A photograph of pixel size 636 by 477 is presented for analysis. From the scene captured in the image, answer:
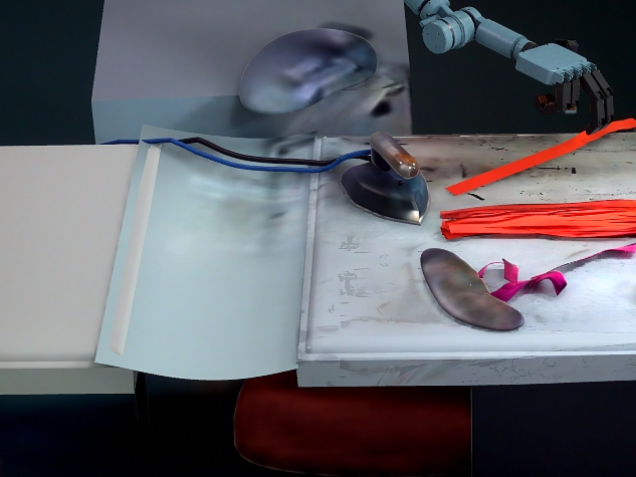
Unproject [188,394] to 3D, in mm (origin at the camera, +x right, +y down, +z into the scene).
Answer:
(-280, 337, 5335)

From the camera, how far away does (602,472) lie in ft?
13.772

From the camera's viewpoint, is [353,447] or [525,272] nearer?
[525,272]

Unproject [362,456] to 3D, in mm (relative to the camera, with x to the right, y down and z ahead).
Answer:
(90, 444, 5024)

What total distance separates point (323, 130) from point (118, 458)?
2.838ft

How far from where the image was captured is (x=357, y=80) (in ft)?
15.671

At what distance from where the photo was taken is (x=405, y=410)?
5.040 meters

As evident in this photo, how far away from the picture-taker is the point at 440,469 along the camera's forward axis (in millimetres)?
5036

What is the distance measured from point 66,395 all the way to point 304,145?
1.000 meters

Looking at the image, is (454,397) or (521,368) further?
(454,397)

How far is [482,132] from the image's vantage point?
6.232m

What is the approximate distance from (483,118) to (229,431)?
142.3 cm

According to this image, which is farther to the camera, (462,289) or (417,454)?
(417,454)

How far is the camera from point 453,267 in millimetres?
4213

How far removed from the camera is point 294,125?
4808 millimetres

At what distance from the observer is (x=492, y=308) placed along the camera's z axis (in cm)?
410.5

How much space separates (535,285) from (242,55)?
994mm
